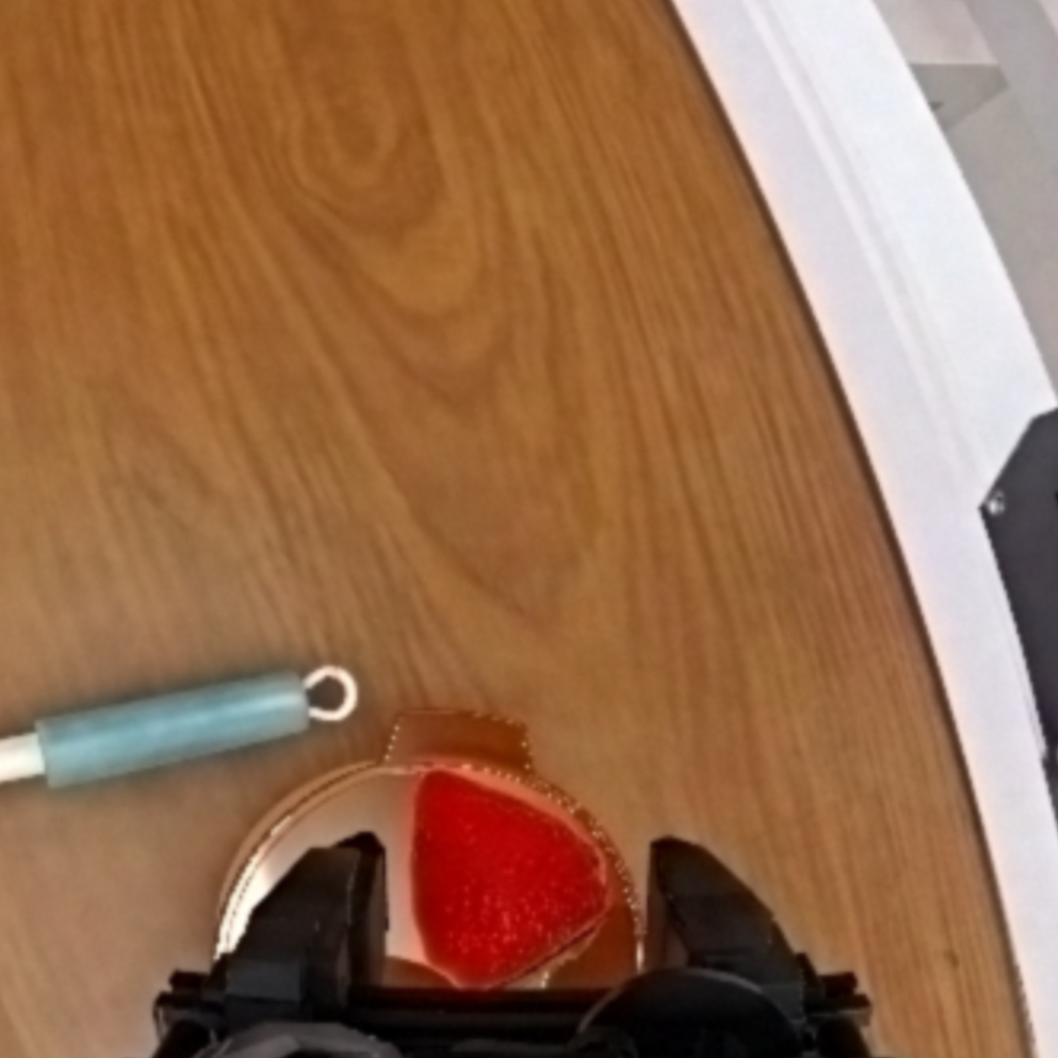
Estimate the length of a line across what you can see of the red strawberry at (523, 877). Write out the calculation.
Real size: about 3.7 cm
Edge pixels: (407, 877), (604, 877)
Apparent size = 604 - 407 = 197 px
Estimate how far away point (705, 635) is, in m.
0.245
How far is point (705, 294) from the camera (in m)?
0.266
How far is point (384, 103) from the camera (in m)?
0.242
